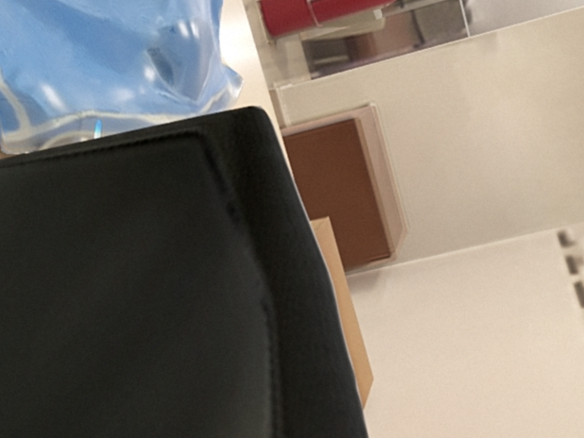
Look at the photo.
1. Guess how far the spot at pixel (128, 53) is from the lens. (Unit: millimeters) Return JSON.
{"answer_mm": 627}
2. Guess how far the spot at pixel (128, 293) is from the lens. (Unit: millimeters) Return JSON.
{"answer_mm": 236}
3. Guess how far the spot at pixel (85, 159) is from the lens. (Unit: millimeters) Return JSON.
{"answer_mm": 262}
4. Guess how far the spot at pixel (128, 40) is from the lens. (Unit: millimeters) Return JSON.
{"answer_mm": 630}
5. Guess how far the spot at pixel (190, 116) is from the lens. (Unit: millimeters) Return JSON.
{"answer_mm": 690}
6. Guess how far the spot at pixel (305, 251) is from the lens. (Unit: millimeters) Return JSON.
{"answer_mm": 237}
